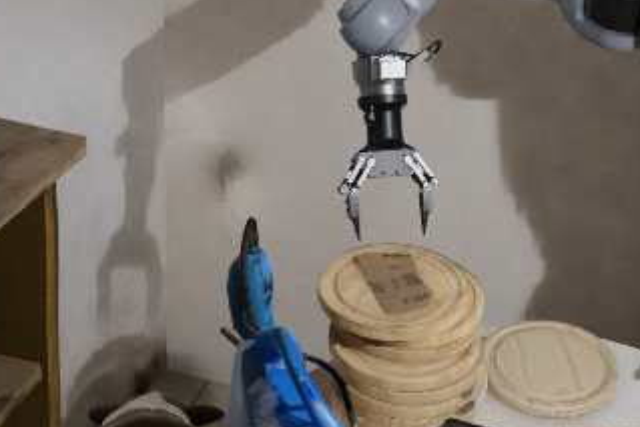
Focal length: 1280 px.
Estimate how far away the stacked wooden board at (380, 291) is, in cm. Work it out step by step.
Real size ≈ 20.4 cm
Edges: (317, 291), (469, 291)
Size in the image = 469 - 317 = 152 px
Depth = focal length × real size / size in the image = 1280 × 20.4 / 152 = 171.8 cm
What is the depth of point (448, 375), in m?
1.659
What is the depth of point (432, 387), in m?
1.653
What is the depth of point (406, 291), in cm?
170.2
